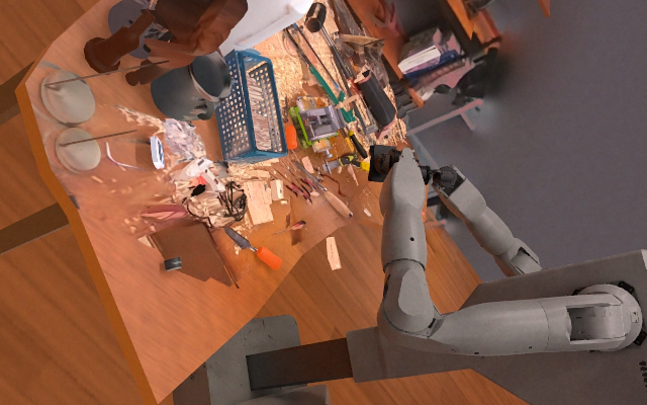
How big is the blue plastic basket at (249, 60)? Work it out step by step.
True size ≈ 29.2 cm
Edges: (237, 50), (257, 163)
Size in the image = √((257 − 237)² + (163 − 50)²) = 115 px
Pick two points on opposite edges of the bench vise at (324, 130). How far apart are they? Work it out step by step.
True size ≈ 15.1 cm
Edges: (299, 140), (345, 123)
Size in the image = √((345 − 299)² + (140 − 123)²) = 49 px
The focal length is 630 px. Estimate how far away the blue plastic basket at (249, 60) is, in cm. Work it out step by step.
Depth = focal length × true size / size in the image = 630 × 29.2 / 115 = 160.0 cm
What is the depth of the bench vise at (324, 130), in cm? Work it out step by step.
Depth = focal length × true size / size in the image = 630 × 15.1 / 49 = 194.1 cm
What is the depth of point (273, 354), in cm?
214.7
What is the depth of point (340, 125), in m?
1.919
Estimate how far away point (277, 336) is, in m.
2.375
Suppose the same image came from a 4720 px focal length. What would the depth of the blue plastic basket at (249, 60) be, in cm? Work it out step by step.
Depth = focal length × true size / size in the image = 4720 × 29.2 / 115 = 1198.5 cm
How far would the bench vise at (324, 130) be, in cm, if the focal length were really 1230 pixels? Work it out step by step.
Depth = focal length × true size / size in the image = 1230 × 15.1 / 49 = 379.0 cm
